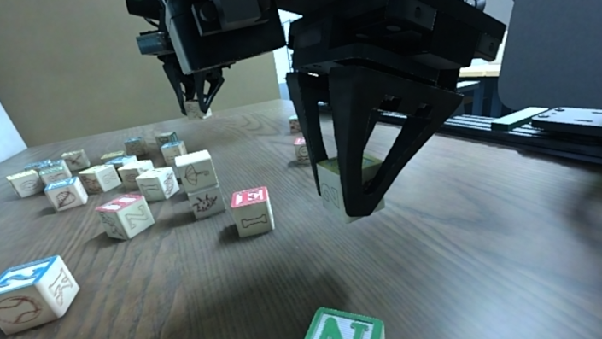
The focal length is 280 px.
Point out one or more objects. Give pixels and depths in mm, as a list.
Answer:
- cube (332, 186): 155 mm

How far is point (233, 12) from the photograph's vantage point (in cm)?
9.0

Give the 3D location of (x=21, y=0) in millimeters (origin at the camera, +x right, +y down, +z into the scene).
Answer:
(-713, -436, 790)

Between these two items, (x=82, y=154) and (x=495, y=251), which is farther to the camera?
(x=82, y=154)

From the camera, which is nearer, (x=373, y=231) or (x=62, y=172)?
(x=373, y=231)

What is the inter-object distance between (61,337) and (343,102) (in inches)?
8.38

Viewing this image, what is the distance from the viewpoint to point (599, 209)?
193 mm

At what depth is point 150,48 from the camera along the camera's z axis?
40.9 centimetres

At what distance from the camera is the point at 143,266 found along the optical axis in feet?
0.742

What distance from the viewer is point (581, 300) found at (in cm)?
13.1

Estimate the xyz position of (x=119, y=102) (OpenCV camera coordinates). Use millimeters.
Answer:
(-574, -212, 945)

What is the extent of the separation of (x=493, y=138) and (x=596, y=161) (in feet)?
0.349

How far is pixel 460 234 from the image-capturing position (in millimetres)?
195

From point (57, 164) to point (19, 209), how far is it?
0.106 meters

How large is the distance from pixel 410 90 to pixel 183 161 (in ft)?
0.710

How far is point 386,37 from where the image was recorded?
0.451 feet

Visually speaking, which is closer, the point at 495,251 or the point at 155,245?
the point at 495,251

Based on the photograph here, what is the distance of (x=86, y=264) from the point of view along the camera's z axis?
0.243 meters
